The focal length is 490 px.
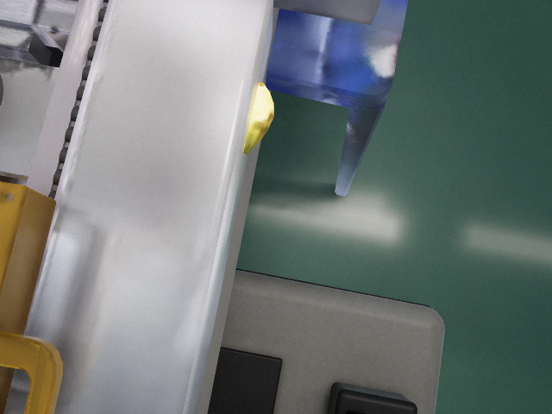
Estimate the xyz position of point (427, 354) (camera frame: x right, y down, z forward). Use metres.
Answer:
(0.268, 0.262, 0.871)

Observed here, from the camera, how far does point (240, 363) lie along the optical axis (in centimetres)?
85.1

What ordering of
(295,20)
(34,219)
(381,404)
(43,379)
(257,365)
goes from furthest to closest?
(257,365)
(381,404)
(295,20)
(34,219)
(43,379)

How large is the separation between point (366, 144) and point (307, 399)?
450mm

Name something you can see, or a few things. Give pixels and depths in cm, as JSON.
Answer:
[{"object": "yellow wedge", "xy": [255, 134], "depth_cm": 34.6}]

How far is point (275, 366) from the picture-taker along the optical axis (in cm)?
85.2

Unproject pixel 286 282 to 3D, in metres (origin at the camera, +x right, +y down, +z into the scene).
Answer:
(0.020, 0.139, 0.904)

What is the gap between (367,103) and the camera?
69.0cm

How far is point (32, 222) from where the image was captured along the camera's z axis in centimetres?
30.0

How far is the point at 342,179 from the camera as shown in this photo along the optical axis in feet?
3.33

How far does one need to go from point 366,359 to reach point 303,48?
1.754ft

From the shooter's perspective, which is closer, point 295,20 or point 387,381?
point 295,20

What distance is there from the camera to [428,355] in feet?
2.86

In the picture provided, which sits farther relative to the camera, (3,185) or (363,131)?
(363,131)

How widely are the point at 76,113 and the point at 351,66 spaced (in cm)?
43.0

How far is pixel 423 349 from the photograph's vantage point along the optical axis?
0.87 meters

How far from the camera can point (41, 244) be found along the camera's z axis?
0.32 meters

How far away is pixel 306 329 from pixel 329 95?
0.41 metres
